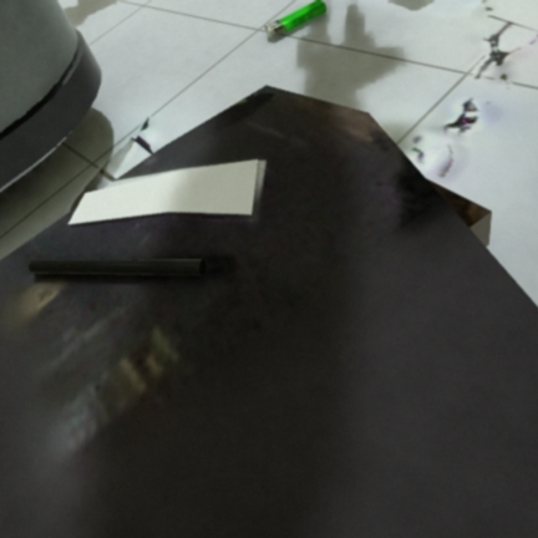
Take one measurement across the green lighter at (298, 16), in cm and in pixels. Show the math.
Real size ≈ 8.4 cm
Edge pixels: (266, 33), (324, 4)
Apparent size = sqrt((324 - 266)^2 + (33 - 4)^2) = 65 px
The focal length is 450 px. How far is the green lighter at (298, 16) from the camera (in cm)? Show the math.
Distance from the camera = focal length * real size / apparent size = 450 * 8.4 / 65 = 58.2 cm
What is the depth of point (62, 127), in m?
0.488
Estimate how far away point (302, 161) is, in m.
0.285
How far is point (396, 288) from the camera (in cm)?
21.3
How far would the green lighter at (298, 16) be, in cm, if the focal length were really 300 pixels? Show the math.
Distance from the camera = focal length * real size / apparent size = 300 * 8.4 / 65 = 38.8 cm
